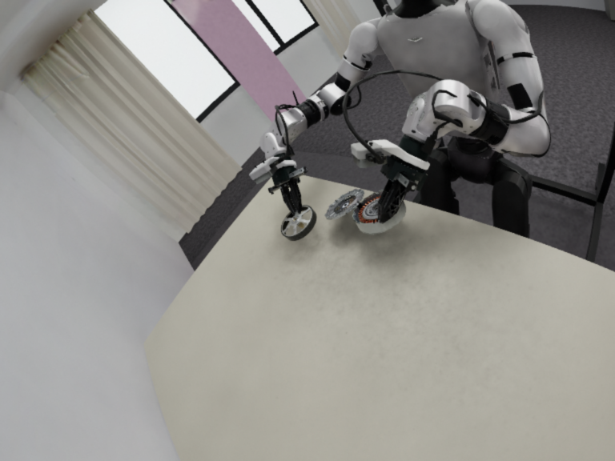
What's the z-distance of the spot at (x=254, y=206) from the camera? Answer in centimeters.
~85.5 cm
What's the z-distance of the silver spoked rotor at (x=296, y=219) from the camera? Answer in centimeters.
~56.9 cm
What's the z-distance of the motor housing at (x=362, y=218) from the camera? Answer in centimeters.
~46.7 cm
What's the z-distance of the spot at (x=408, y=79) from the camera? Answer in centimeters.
~44.8 cm
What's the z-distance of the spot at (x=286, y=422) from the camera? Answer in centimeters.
~38.1 cm
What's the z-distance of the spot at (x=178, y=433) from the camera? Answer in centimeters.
~46.8 cm
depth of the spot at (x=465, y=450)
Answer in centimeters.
~22.2 cm
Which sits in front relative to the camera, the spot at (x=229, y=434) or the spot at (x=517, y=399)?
The spot at (x=517, y=399)
